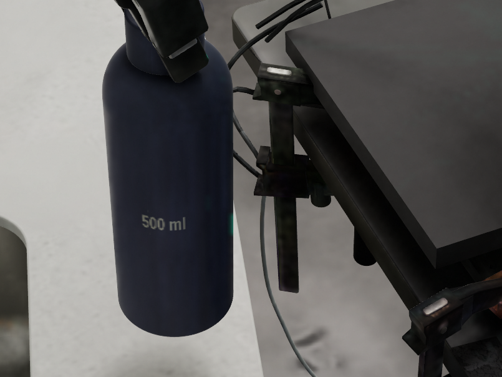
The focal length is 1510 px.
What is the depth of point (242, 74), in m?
2.572
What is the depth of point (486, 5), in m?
1.202
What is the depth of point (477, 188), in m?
1.054
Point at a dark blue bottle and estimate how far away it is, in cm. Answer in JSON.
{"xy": [174, 137], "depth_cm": 80.7}
